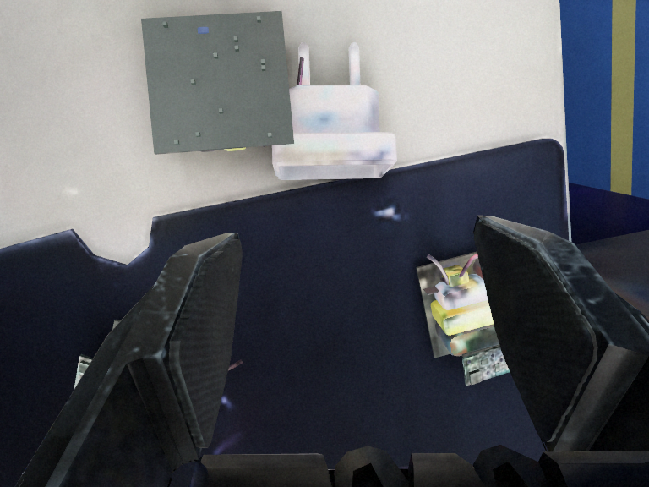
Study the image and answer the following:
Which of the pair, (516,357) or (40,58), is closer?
(516,357)

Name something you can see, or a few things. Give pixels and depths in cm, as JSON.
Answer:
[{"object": "circuit board", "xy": [222, 75], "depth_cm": 13.5}, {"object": "plug housing", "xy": [323, 148], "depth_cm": 13.9}]

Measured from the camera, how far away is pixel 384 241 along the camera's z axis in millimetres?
178

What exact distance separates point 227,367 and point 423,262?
0.374ft

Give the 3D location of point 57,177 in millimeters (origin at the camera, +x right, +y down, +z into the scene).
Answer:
(-105, -26, 163)

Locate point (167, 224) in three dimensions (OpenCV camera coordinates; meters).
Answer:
(-0.064, -0.008, 0.169)

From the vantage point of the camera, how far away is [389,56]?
6.27 inches

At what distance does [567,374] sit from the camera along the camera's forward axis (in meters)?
0.065

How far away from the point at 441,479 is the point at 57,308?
0.629 feet

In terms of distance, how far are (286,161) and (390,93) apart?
56 millimetres

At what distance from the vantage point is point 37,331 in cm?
17.8

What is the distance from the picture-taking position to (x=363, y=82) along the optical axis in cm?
16.1

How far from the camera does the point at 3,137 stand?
15.7 centimetres

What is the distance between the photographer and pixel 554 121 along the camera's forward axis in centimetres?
17.1

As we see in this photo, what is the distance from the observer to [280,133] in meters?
0.137

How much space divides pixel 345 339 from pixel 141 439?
0.135m

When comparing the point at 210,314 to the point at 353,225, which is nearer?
the point at 210,314

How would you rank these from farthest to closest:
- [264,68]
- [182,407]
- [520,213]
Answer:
[520,213]
[264,68]
[182,407]
